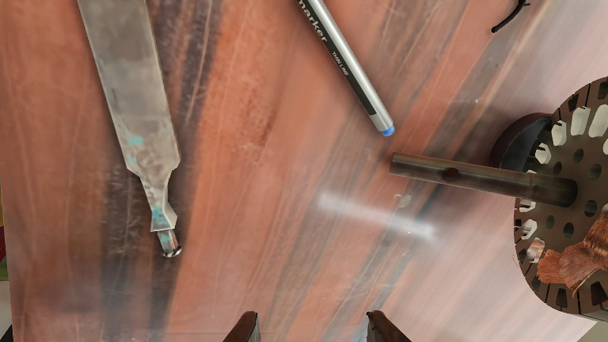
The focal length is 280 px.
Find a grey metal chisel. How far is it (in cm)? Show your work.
Pixel: (147, 133)
Opposite edges: (115, 131), (172, 114)
Size in the image = √((172 - 115)² + (131 - 114)²) = 59 px
Real size ≈ 2.8 cm
Distance = focal length × real size / size in the image = 280 × 2.8 / 59 = 13.3 cm
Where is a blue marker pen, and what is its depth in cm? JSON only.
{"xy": [337, 47], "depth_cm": 14.2}
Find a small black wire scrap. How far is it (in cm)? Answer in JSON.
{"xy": [520, 2], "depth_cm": 16.3}
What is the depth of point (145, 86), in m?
0.136
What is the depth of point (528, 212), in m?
0.198
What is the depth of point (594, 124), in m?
0.148
